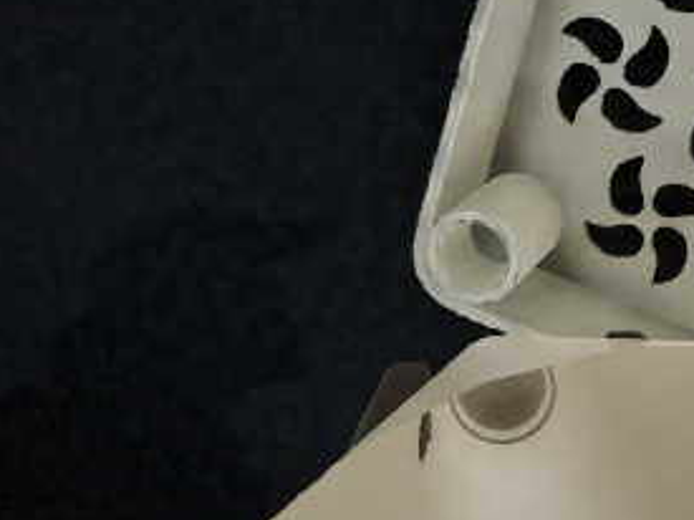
From the viewpoint of this photo, the white perforated tray at (488,152) is 30.3 centimetres away.
The distance between the lens and the surface at (387,71) is 31.6 centimetres.
Of the surface at (558,518) and the surface at (140,102), the shallower in depth is the surface at (558,518).
Of the two, the surface at (536,432) and the surface at (367,82), the farther is the surface at (367,82).
Seen from the camera, of the surface at (347,109) and the surface at (692,496) the further one is the surface at (347,109).
The distance of the surface at (558,518) from the white perforated tray at (488,152) is about 19.5 centimetres.
